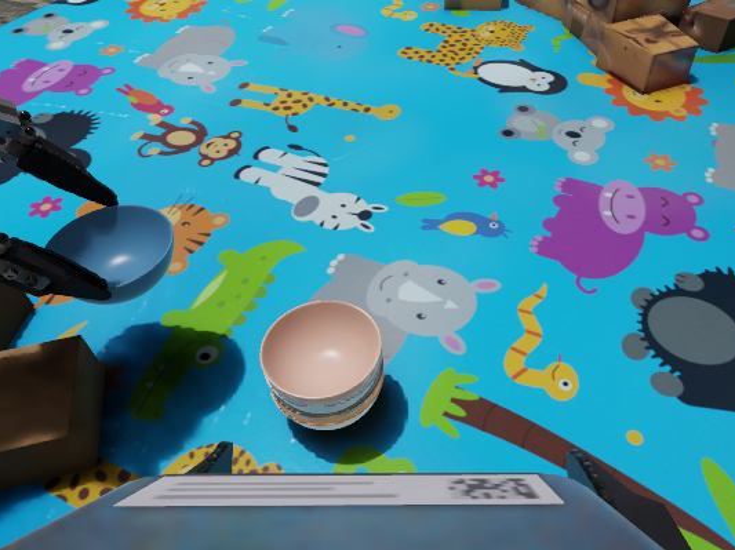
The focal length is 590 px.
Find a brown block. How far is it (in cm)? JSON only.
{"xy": [623, 50], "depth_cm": 71.7}
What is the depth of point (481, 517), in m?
0.034
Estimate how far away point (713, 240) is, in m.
0.546
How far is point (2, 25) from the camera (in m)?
0.860
